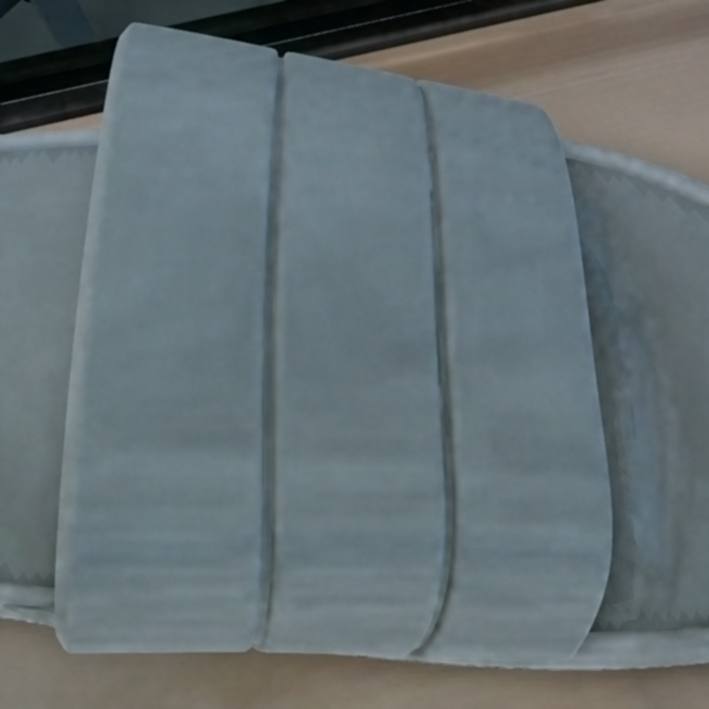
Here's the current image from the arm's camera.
### Say whether the surface at (537, 677) sits closer to the lens than the surface at (90, 299) does.
A: No B: Yes
A

### i need the depth for the surface at (73, 433)
A: 9.9 cm B: 6.6 cm
A

### which is deeper the surface at (671, 374) or the surface at (541, 377)
A: the surface at (671, 374) B: the surface at (541, 377)
A

### depth from camera for the surface at (219, 228)
A: 45.0 cm B: 11.3 cm C: 22.6 cm
B

